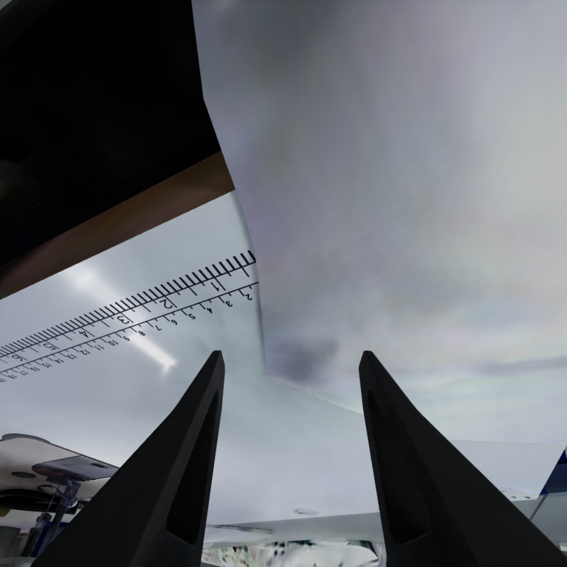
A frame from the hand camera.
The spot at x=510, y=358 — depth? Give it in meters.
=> 0.147 meters or so.
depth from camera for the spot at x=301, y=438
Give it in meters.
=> I'd estimate 0.236 meters.
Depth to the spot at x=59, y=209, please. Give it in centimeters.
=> 93.6 centimeters.
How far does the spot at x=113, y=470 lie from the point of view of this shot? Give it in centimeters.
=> About 29.5 centimeters.
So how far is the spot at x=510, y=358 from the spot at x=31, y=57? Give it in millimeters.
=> 1037 millimeters
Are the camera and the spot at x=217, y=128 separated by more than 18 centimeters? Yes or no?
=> no
